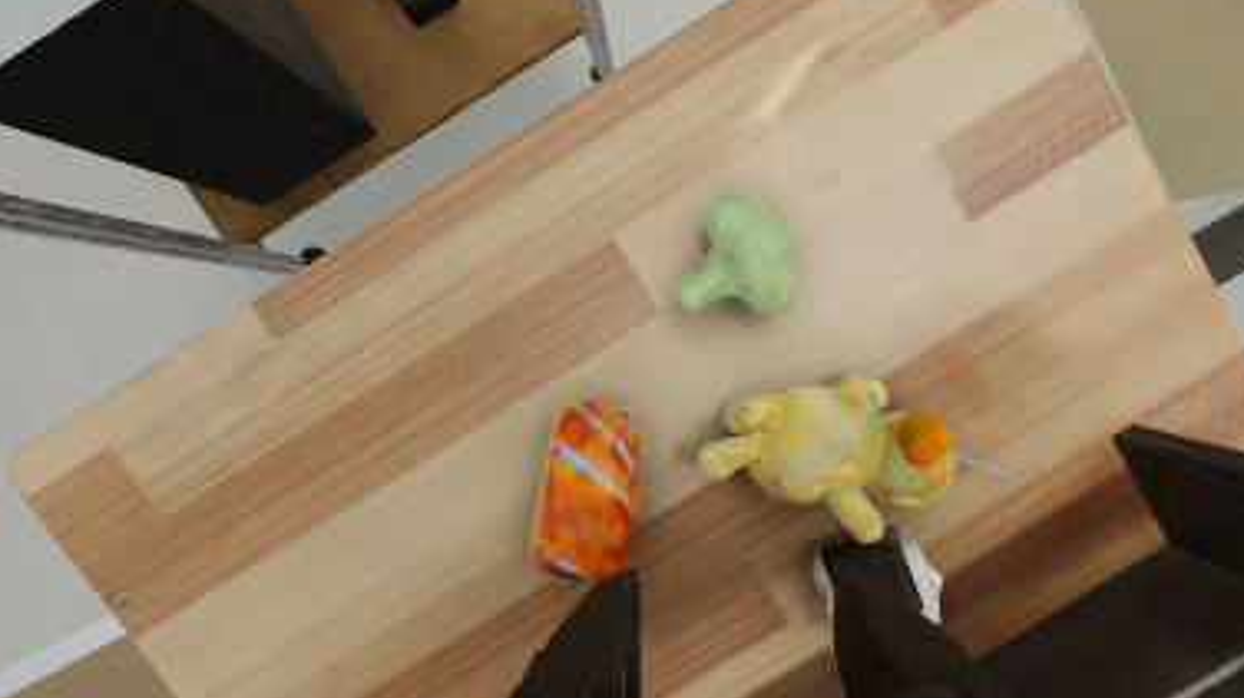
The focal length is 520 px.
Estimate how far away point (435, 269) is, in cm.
17.7
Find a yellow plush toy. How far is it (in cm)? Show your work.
Pixel: (894, 461)
Opposite edges: (832, 512), (886, 388)
Apparent span = sqrt((886 - 832)**2 + (512 - 388)**2) = 135 px
Physical span ~ 4.2 cm
Distance from the camera = focal length * physical span / apparent span = 520 * 4.2 / 135 = 16.2 cm
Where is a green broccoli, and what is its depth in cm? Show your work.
Pixel: (759, 243)
Opposite edges: (734, 192), (734, 297)
Apparent span = 297 - 192 = 105 px
Physical span ~ 3.1 cm
Distance from the camera = focal length * physical span / apparent span = 520 * 3.1 / 105 = 15.4 cm
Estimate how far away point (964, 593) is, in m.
0.192
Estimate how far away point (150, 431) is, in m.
0.179
